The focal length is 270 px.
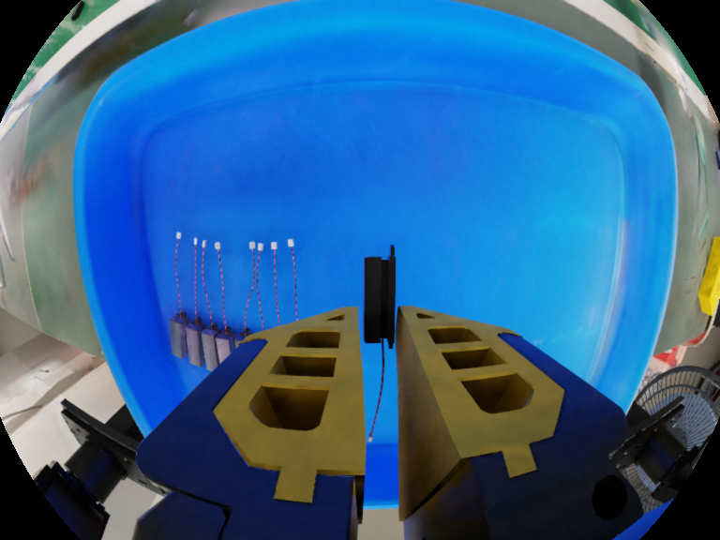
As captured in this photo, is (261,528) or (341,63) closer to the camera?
(261,528)

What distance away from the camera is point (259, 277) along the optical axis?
0.129m

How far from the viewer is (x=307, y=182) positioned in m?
0.118

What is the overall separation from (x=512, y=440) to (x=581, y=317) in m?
0.171

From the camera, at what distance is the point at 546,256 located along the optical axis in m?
0.124

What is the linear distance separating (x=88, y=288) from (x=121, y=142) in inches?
3.30

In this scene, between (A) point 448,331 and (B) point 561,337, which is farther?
(B) point 561,337

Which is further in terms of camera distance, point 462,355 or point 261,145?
point 261,145

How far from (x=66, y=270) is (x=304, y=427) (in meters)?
0.271

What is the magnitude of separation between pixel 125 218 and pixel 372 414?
19.0 centimetres

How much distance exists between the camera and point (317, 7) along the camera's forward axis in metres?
0.066

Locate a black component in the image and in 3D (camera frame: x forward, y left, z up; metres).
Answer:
(382,272), at (0.078, -0.007, -0.001)

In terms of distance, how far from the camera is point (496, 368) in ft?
0.128

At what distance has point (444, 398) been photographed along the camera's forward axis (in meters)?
0.033

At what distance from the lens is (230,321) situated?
0.444 ft

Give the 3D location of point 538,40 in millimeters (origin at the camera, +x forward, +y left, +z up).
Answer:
(66, -77, 99)

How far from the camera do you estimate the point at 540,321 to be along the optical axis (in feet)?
0.437

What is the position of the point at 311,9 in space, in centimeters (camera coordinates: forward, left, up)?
(6.6, 1.8, 9.9)
